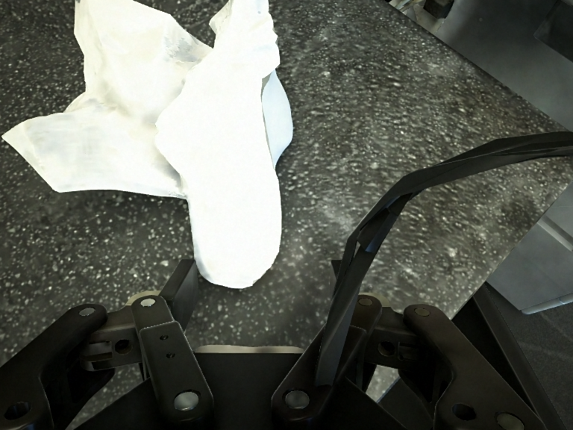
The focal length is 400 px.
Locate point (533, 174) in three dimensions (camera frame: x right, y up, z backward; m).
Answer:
(0.165, 0.027, -0.270)

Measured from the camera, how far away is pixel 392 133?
280 millimetres

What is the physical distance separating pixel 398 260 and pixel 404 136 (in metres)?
0.091

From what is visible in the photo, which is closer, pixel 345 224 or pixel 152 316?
pixel 152 316

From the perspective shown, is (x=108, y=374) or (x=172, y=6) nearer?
(x=108, y=374)

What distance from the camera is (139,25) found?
20.8 centimetres

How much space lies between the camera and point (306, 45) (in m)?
0.309

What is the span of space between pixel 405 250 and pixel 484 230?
0.053 meters

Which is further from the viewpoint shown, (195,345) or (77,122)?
(195,345)

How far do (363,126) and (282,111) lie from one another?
6.7 centimetres

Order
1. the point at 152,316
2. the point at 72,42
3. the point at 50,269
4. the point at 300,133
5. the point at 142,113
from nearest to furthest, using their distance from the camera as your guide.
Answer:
the point at 152,316 → the point at 142,113 → the point at 50,269 → the point at 300,133 → the point at 72,42

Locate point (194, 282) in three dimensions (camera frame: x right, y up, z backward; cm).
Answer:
(-4.2, -3.1, -18.3)

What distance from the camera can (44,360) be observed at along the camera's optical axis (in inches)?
4.45

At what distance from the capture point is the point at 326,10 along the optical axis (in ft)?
1.065

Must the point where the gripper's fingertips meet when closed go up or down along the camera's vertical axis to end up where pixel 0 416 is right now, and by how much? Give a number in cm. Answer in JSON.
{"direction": "down", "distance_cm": 1.9}

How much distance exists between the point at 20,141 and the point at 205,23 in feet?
0.651

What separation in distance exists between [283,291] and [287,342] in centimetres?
2.8

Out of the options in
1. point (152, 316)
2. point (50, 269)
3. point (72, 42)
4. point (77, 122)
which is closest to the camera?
point (152, 316)

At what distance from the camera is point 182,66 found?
22.2 centimetres

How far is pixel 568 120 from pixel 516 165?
0.467 meters

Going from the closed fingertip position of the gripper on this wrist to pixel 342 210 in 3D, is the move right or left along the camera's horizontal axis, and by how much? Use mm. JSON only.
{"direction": "right", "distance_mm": 46}

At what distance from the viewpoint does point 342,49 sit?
30.9 cm

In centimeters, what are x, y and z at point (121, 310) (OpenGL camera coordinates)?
(-6.0, -3.5, -14.7)

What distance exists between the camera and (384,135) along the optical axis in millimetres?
279

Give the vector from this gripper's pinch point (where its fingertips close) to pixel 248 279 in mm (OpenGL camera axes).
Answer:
(-8, -4, -3)

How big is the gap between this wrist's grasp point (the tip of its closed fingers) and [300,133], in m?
0.120

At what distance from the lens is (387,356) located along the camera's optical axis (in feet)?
0.460
